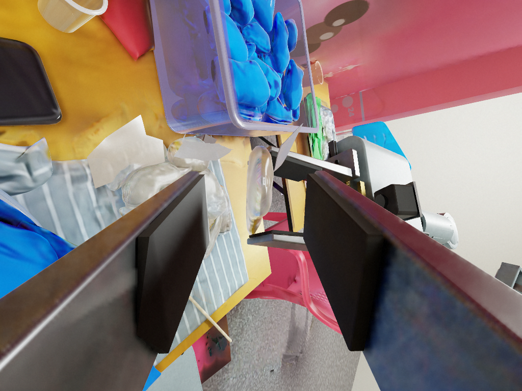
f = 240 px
Would moving the gripper 0.6 metres in its pointing direction leave it still before the blue stuffed pouch at (x=279, y=28)?
=> No
Would you need to slide right to line up with the blue stuffed pouch at (x=279, y=28)?
=> Yes
Sideways move to line up with the clear plastic pouch at (x=254, y=196), please. (in metres)
=> Left: 0.001 metres
Can you tell me the distance from the gripper's fingers to pixel (x=133, y=169)? (in metres)
=> Approximately 0.249 metres
Sideways, where's pixel (x=115, y=212) compared to the fingertips? (in metres)
=> Left: 0.169 metres
